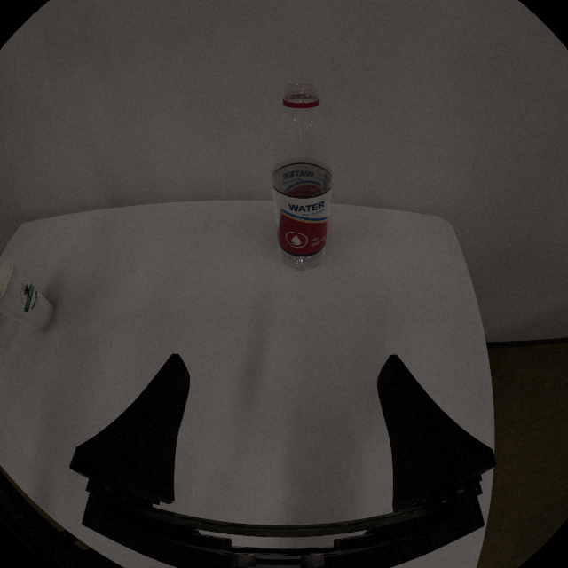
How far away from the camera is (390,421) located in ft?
0.335

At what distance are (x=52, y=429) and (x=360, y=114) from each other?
2.061 feet

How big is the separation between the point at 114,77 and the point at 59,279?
1.240 feet

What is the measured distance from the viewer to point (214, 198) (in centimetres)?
44.1

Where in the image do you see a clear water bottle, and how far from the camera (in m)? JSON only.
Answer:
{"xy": [306, 212], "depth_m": 0.245}

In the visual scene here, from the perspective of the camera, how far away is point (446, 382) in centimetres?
24.4

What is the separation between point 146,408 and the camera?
0.081 metres

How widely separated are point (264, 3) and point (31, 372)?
631 mm

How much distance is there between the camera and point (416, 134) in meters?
0.284

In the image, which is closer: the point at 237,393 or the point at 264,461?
the point at 264,461

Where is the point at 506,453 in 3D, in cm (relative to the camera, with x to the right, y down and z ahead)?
(103.5, 78.7, 66.1)

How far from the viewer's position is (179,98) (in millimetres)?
273

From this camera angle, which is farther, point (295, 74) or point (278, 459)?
point (295, 74)

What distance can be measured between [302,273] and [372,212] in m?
0.172

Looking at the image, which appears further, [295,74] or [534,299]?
[534,299]

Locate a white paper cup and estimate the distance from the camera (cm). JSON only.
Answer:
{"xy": [27, 304], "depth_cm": 25.4}

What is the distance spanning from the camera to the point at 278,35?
19.7cm

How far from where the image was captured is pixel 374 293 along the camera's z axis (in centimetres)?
31.4

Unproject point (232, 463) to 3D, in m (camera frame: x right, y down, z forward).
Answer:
(-0.053, 0.187, 0.215)
